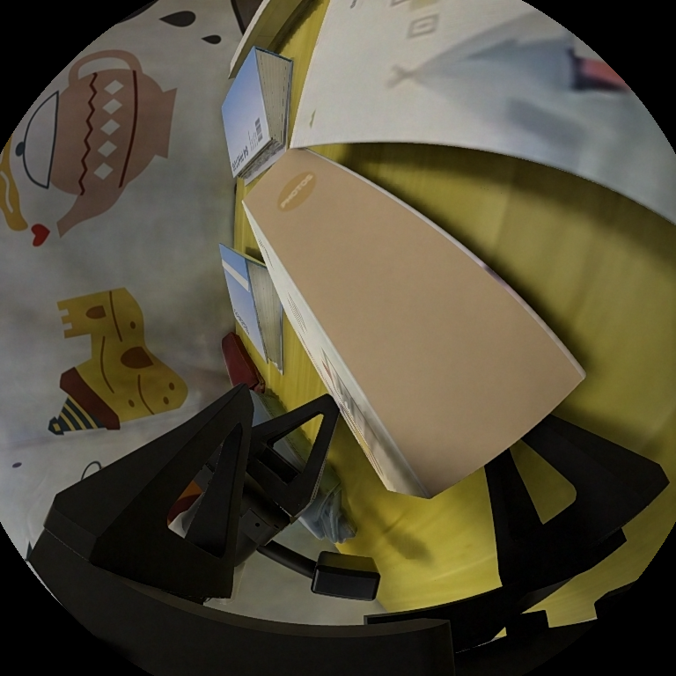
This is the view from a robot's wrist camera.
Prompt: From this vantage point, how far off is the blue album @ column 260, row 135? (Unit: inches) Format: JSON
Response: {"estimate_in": 8}

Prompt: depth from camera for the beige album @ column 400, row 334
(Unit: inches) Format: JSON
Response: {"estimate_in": 3}

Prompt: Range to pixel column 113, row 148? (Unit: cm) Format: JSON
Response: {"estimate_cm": 20}

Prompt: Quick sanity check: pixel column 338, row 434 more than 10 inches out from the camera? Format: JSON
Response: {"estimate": false}

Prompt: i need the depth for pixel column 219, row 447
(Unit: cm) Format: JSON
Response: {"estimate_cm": 13}

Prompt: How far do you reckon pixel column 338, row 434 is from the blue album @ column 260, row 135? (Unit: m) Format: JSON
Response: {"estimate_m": 0.29}

